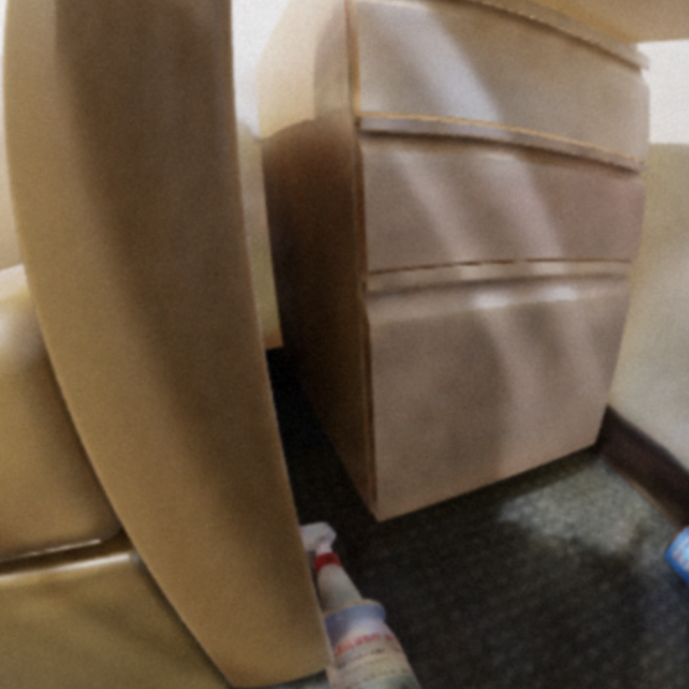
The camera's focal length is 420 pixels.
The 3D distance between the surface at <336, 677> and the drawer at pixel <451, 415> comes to 30cm.
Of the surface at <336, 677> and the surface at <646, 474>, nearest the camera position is the surface at <336, 677>.
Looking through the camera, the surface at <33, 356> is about 16cm away.
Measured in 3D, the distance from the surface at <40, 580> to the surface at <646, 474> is 81cm.
